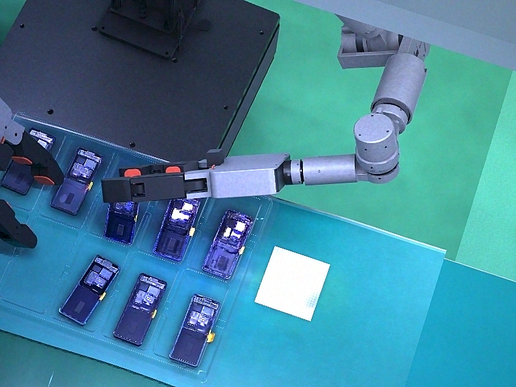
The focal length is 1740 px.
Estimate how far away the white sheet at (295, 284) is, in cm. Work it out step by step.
Physical span: about 10.3 cm
Opposite edges: (264, 273), (319, 292)
Span in the image = sqrt((319 - 264)^2 + (292 - 273)^2) = 58 px
Depth = focal length * physical span / span in the image = 1740 * 10.3 / 58 = 309.0 cm
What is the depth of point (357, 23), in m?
2.92
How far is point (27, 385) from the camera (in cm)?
296.5
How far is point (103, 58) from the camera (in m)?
3.69
